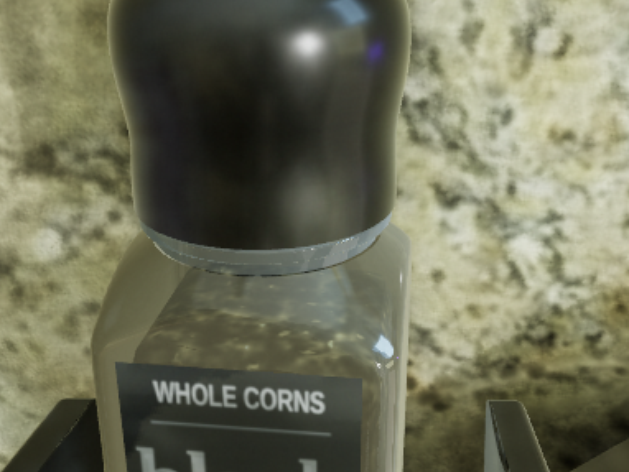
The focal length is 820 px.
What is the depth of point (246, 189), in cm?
12.3
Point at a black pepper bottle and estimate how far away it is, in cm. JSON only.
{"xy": [259, 410], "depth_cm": 13.3}
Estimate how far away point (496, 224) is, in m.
0.174
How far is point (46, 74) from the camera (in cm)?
17.1
